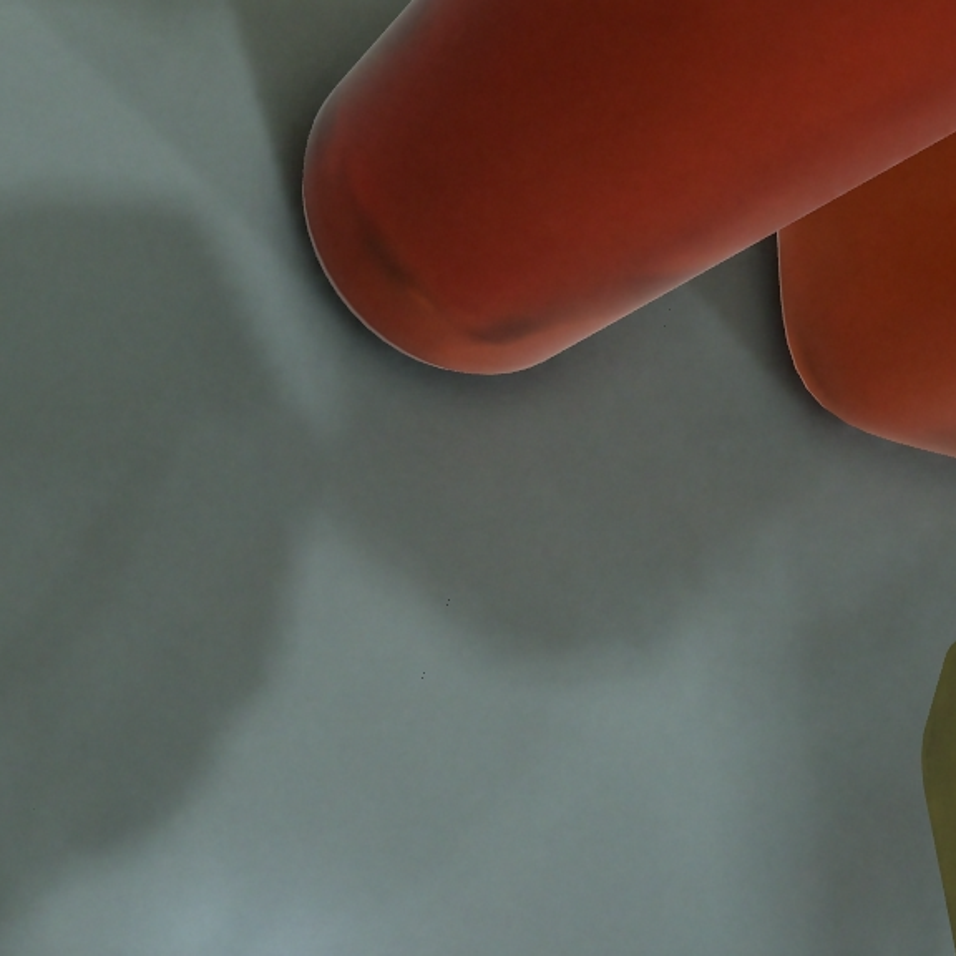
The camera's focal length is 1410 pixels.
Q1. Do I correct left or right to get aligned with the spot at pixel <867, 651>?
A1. right

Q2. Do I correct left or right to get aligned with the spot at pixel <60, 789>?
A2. left

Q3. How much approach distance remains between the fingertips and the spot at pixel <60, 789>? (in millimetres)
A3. 41 millimetres

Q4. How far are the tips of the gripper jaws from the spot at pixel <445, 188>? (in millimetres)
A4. 92 millimetres

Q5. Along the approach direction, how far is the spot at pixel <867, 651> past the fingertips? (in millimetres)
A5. 104 millimetres

